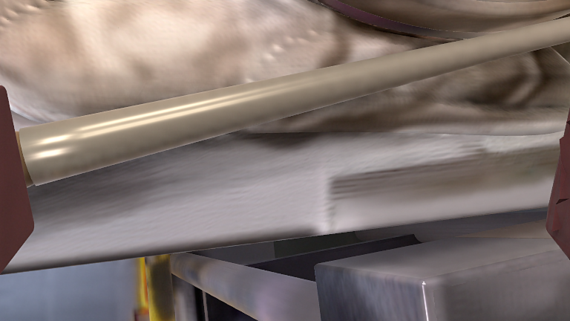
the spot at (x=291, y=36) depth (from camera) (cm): 20.2
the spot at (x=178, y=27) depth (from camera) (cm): 17.9
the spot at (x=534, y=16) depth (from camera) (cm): 21.1
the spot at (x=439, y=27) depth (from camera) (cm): 21.2
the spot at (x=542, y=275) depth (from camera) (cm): 15.4
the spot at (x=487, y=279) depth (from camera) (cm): 14.9
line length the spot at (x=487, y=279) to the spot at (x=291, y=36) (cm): 10.4
